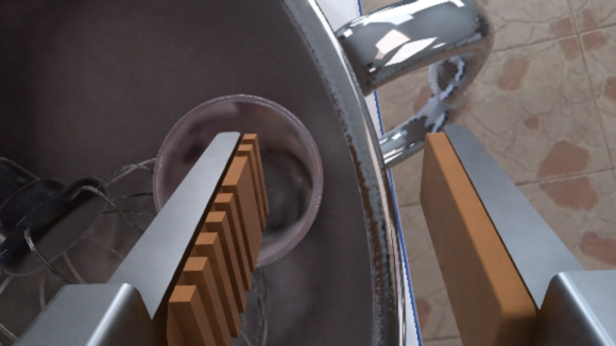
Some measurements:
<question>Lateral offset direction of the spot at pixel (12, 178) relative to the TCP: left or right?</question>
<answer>left</answer>
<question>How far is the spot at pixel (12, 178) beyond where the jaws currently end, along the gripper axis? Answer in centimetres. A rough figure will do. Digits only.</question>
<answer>9</answer>
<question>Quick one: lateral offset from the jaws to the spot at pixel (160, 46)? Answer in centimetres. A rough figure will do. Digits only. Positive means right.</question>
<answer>-9</answer>
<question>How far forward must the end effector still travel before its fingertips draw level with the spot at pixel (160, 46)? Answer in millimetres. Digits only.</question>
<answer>136</answer>
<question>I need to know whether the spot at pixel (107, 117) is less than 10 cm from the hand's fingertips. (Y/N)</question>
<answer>N</answer>
